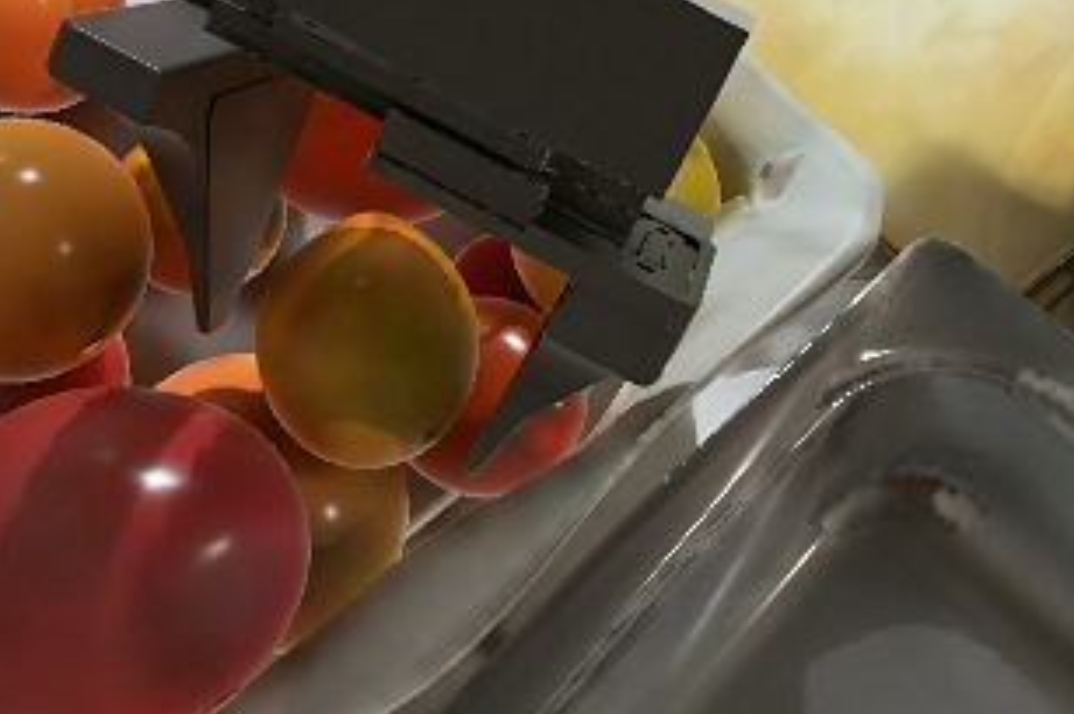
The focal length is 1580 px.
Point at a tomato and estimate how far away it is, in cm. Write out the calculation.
Pixel: (43, 295)
Endpoints: (13, 119), (13, 380)
Span in the image = 380 − 119 = 261 px
True span ≈ 5.8 cm
Depth = focal length × true span / span in the image = 1580 × 5.8 / 261 = 35.1 cm
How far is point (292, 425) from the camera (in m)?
0.350
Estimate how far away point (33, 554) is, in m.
0.289
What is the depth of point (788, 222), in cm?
40.1
